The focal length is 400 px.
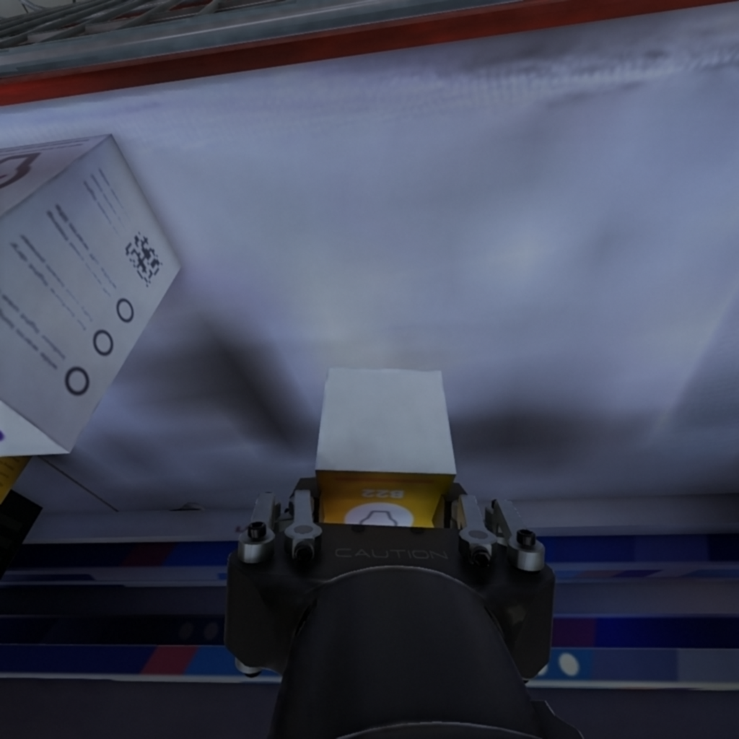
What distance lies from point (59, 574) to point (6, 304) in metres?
0.49

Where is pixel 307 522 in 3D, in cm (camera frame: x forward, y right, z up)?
(12.2, -1.9, -4.7)

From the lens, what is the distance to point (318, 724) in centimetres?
5.4

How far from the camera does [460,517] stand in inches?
5.74

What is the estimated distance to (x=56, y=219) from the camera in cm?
14.0

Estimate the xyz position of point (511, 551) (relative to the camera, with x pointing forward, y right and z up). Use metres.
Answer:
(0.112, 0.040, -0.051)

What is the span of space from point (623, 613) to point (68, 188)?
1.869 ft

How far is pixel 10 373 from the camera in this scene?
12.0 cm

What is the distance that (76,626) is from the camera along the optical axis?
18.59 inches

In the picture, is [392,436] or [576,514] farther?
[576,514]

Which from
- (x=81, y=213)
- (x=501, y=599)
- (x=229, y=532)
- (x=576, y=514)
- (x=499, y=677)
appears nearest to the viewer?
(x=499, y=677)

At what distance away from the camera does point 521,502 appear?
424 millimetres

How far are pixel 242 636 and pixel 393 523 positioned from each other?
0.11 m

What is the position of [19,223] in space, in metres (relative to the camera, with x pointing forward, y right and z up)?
(0.126, -0.111, 0.046)

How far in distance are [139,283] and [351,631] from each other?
0.17 metres

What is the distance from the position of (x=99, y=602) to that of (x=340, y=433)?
51.8cm

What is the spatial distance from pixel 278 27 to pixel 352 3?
0.02 metres

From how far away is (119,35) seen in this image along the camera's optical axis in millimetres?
119

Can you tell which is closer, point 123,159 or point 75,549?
point 123,159

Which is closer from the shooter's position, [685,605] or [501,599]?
[501,599]

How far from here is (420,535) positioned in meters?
0.13

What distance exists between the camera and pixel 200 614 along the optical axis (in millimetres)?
465

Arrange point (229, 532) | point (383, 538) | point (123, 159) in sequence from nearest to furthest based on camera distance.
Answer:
point (383, 538), point (123, 159), point (229, 532)
